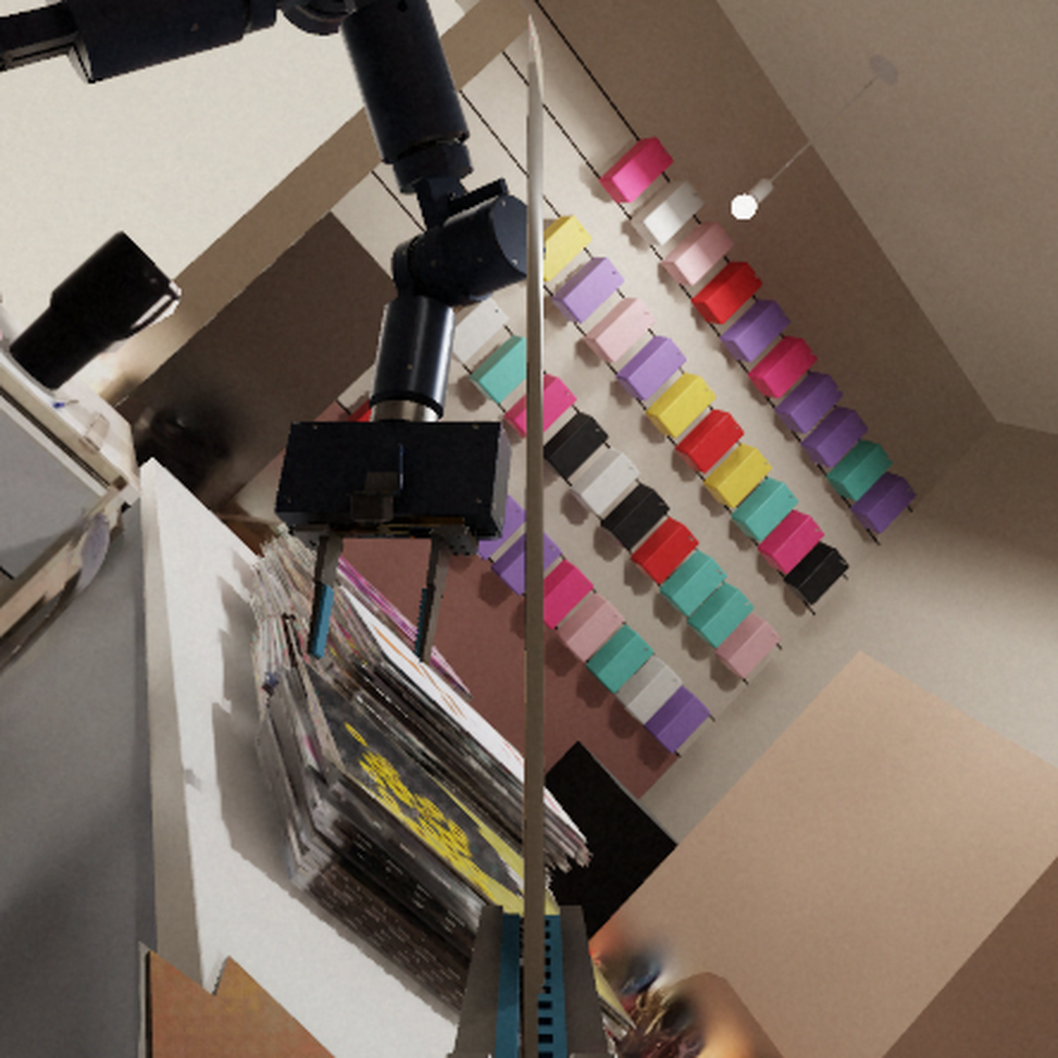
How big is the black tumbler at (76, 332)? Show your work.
Actual span: about 20.8 cm
Opposite edges: (31, 375), (154, 262)
Apparent span = sqrt((154 - 31)^2 + (375 - 262)^2) = 167 px
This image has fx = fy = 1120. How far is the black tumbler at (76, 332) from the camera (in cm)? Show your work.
Depth = focal length * actual span / apparent span = 1120 * 20.8 / 167 = 139.5 cm
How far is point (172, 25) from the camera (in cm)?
82.5
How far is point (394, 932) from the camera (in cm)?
69.0
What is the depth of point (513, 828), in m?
0.987
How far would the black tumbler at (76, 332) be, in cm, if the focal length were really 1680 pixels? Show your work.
Depth = focal length * actual span / apparent span = 1680 * 20.8 / 167 = 209.2 cm
